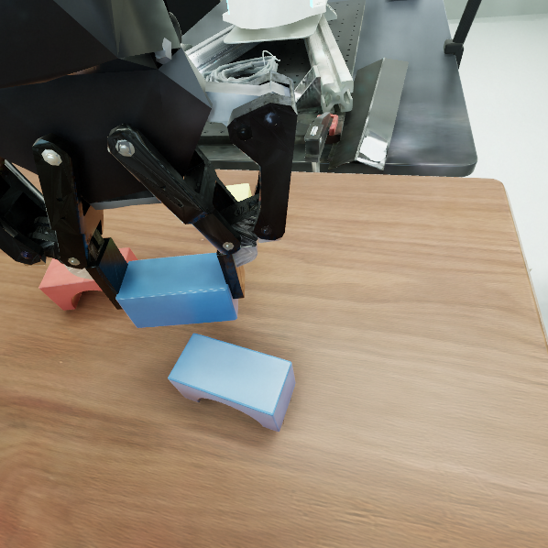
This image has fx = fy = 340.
is the dark grey angled sheet near (379, 99) closer than 30 in to the camera
Write 1 for yes and 0 for no.
1
Does the blue arch block near (202, 356) lie farther from the camera than the spot at pixel (319, 117)? Write 1 for yes and 0 for no.
0
Please report the distance between the lens and the spot at pixel (357, 326). No need to be exact.
Around 9 in.
Measure the spot at pixel (522, 499) to the dark grey angled sheet near (379, 99), straight line. No need to be exact.
About 18 in.
distance the spot at pixel (136, 281) and the spot at pixel (352, 121)
No need to be exact.
15 in
what is distance of the spot at pixel (522, 499) to the camera
No need to be exact.
Roughly 6 in from the viewpoint.
How far back from the lens is the spot at pixel (370, 19)? No need to be exact.
29 in.
What's the camera's distance to the spot at pixel (212, 435)? No need to be exact.
About 7 in.
